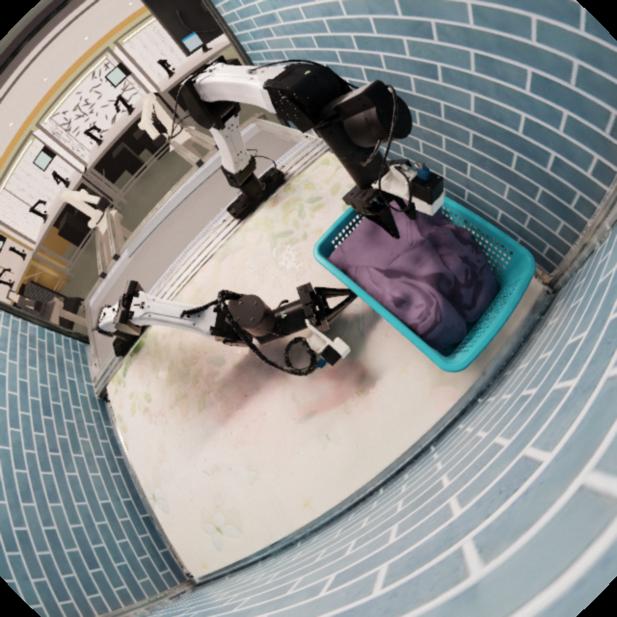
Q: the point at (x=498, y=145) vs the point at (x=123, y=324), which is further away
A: the point at (x=123, y=324)
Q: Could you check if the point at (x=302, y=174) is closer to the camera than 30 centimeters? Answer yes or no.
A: no
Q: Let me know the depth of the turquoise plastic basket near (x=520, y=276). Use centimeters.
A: 39 centimeters
